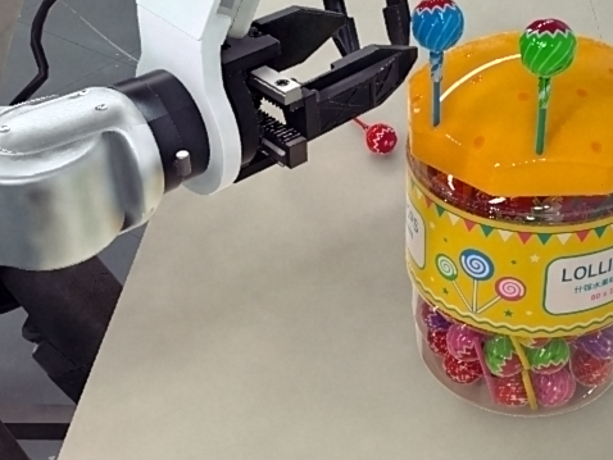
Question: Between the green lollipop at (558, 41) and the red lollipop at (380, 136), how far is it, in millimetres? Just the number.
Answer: 410

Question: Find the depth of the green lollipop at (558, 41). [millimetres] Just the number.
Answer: 482

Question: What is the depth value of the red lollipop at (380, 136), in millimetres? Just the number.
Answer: 889

